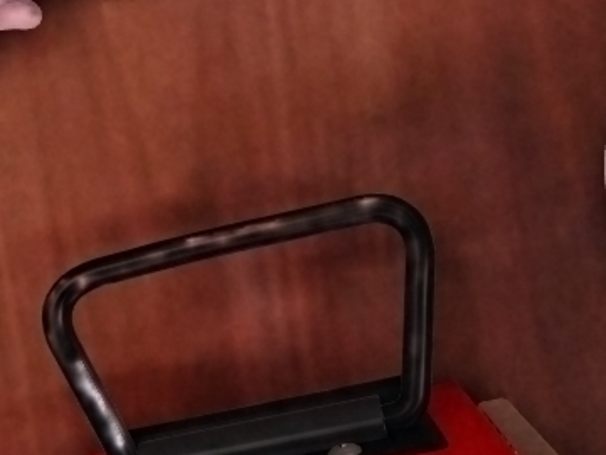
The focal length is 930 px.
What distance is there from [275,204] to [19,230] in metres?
0.077

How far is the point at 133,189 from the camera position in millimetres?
274

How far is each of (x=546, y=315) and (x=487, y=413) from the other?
0.037 metres

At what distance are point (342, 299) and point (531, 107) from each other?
3.10 inches

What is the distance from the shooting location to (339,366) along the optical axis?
0.905ft

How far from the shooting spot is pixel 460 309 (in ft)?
0.902

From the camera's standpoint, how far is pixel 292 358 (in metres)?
0.276

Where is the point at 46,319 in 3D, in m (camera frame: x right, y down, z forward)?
(-0.064, 0.023, 0.230)

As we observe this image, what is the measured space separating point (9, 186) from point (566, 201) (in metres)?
0.165

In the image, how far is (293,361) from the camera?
0.905 feet

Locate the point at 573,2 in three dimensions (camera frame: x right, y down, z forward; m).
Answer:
(0.078, -0.065, 0.271)

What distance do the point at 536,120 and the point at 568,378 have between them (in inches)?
3.00

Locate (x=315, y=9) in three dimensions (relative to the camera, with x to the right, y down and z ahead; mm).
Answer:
(4, -64, 272)

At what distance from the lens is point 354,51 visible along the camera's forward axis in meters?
0.272

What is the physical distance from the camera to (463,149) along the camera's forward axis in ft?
0.896

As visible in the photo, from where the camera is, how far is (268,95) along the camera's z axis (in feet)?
0.895

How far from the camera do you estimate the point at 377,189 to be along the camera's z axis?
27.4cm
